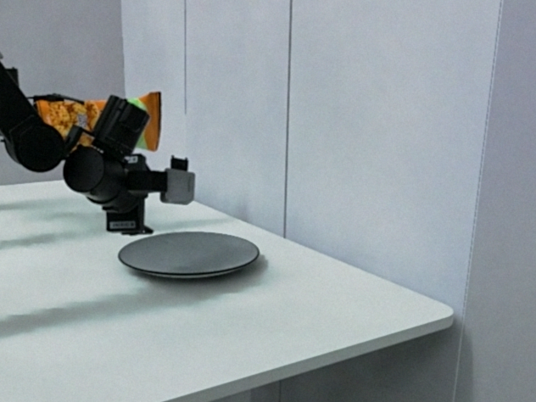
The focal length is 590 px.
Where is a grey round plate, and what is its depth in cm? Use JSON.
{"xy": [179, 250], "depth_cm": 100.2}
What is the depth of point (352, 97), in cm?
91.3
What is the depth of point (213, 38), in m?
1.26
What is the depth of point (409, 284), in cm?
86.3
